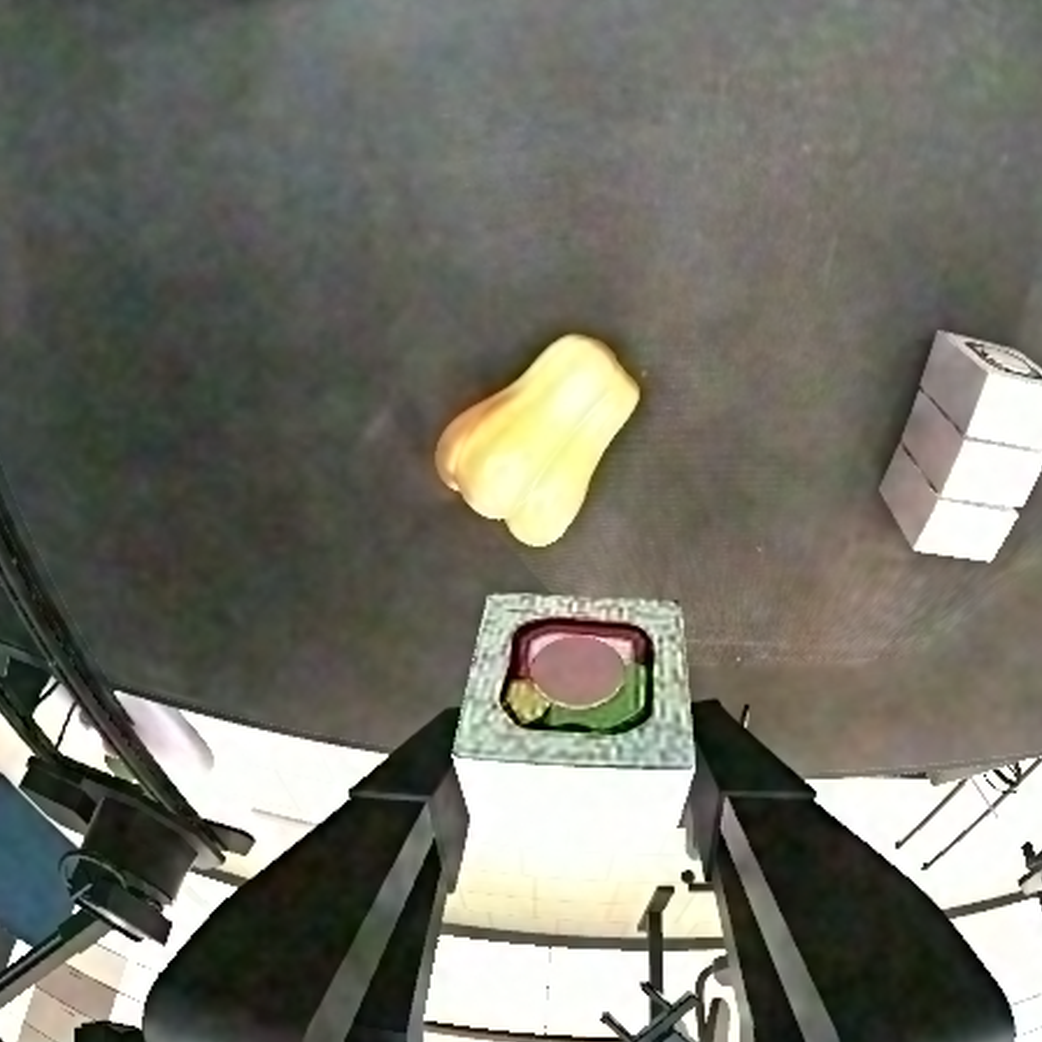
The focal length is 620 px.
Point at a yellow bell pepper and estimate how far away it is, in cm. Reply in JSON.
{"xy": [577, 412], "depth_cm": 16.9}
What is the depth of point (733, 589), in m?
0.250
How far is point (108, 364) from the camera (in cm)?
19.4
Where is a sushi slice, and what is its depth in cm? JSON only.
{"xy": [968, 524], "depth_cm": 18.3}
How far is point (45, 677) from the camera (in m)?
0.441
